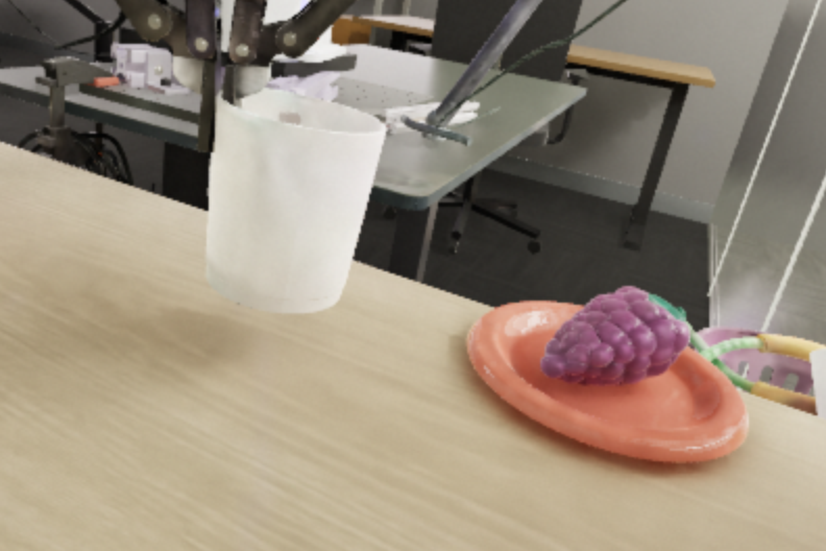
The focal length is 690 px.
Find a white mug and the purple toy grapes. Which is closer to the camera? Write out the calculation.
White mug: at (293, 168), depth ≈ 27.1 cm
Purple toy grapes: at (616, 337), depth ≈ 32.2 cm
Compare the depths: 27.1 < 32.2
Closer: white mug
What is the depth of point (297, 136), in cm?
26.6
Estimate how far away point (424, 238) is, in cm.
174.7
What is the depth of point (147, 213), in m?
0.475
